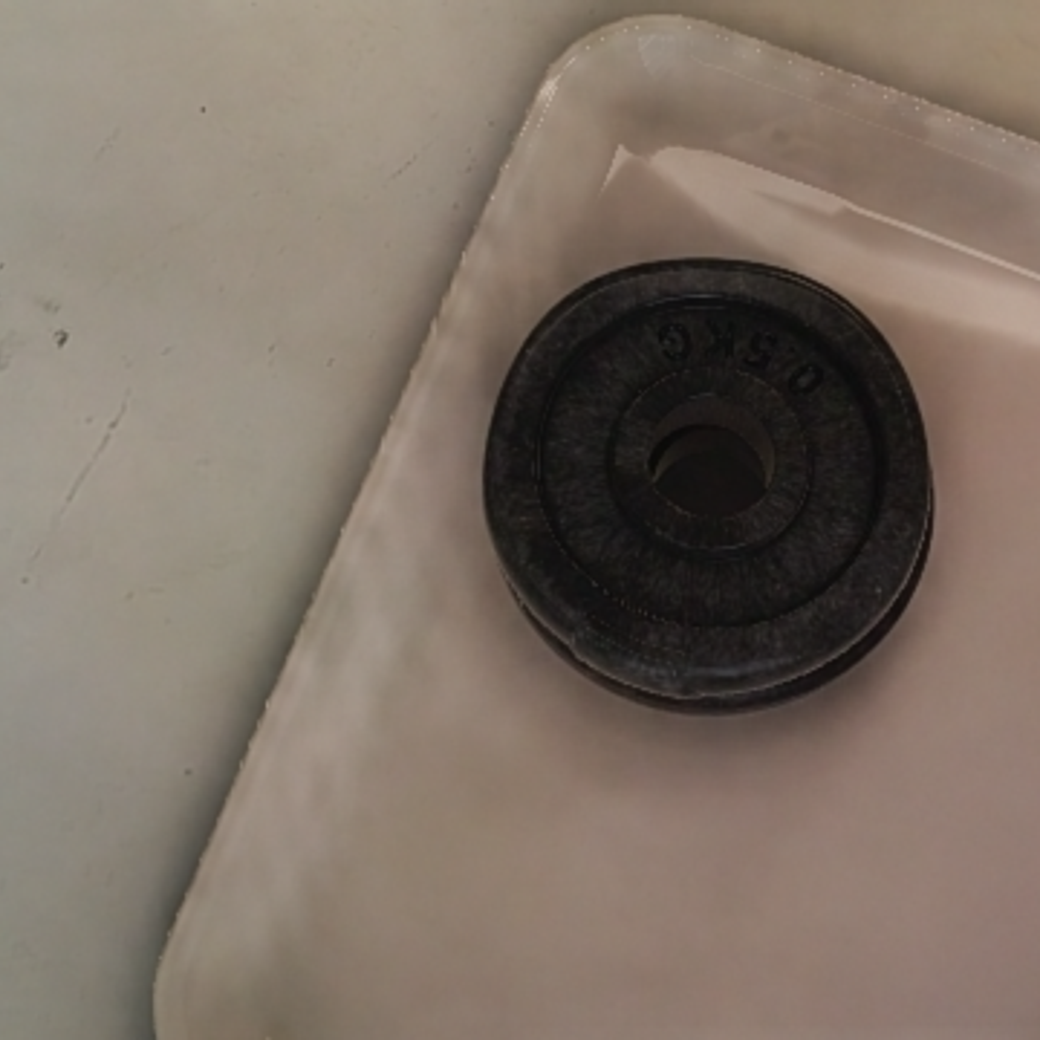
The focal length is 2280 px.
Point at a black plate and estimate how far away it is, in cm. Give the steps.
Position in the image: (634, 377)
Edge pixels: (480, 478), (930, 478)
Apparent size = 930 - 480 = 450 px
Real size ≈ 9.1 cm
Depth = focal length · real size / apparent size = 2280 · 9.1 / 450 = 46.1 cm
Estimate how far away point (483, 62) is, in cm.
52.2
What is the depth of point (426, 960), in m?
0.454
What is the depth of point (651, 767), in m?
0.471
